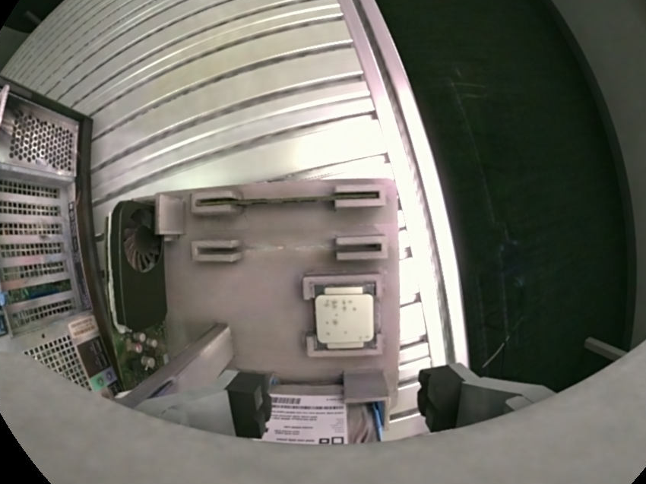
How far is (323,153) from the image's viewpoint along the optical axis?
0.695 ft

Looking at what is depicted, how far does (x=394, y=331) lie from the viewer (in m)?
0.21

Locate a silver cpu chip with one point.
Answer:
[338, 317]

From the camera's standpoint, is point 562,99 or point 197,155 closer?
point 197,155

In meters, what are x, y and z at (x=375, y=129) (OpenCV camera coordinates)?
(0.043, -0.094, 0.208)

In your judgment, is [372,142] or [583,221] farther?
[583,221]

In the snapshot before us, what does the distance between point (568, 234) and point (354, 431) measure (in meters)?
1.50

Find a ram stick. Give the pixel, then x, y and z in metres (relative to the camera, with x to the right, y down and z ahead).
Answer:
(282,200), at (-0.028, -0.028, 0.182)

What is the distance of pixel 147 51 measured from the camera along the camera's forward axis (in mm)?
217

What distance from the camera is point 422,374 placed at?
7.7 cm

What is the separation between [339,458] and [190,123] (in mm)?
282

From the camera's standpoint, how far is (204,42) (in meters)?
0.21

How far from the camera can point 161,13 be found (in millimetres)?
213

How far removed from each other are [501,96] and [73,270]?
1.56 meters

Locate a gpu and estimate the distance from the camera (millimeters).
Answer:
(136,285), 156 millimeters

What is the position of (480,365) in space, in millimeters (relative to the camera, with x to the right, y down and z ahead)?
(733, 603, 1038)

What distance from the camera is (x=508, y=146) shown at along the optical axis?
980 millimetres

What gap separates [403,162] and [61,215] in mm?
364

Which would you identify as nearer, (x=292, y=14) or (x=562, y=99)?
(x=292, y=14)

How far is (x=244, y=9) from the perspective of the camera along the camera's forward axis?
208 mm
